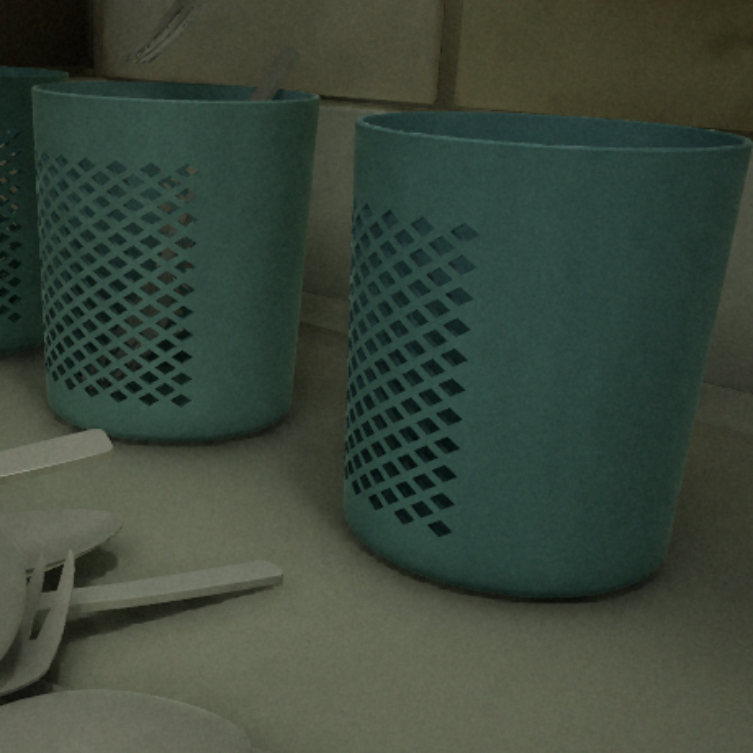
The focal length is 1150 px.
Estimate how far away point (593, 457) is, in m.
0.26
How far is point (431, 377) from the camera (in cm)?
26.3
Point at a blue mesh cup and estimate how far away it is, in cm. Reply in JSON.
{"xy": [82, 141], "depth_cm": 33.7}
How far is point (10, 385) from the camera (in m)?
0.42
